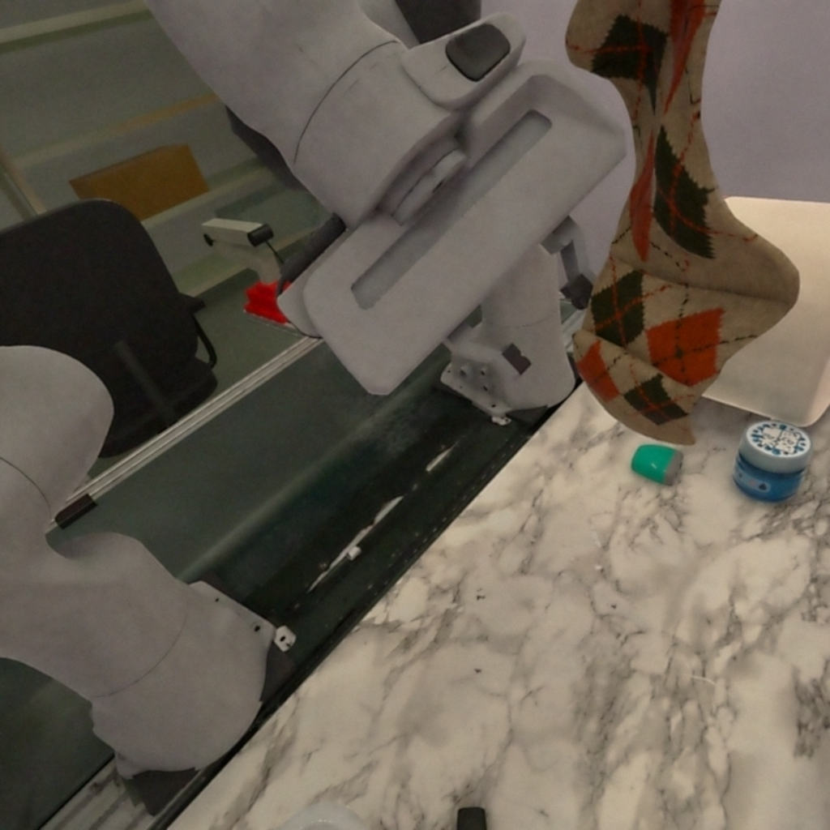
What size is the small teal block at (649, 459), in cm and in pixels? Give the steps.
True size ≈ 4.2 cm
Opposite edges: (634, 453), (667, 466)
Size in the image = √((667 − 634)² + (466 − 453)²) = 35 px
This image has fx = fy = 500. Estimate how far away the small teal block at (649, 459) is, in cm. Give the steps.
Depth = focal length × true size ÷ size in the image = 500 × 4.2 ÷ 35 = 60.0 cm
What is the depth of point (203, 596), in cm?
53.8
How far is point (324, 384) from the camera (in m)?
0.97
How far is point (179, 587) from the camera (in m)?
0.47
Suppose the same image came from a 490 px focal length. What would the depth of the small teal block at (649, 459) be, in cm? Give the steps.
Depth = focal length × true size ÷ size in the image = 490 × 4.2 ÷ 35 = 58.8 cm
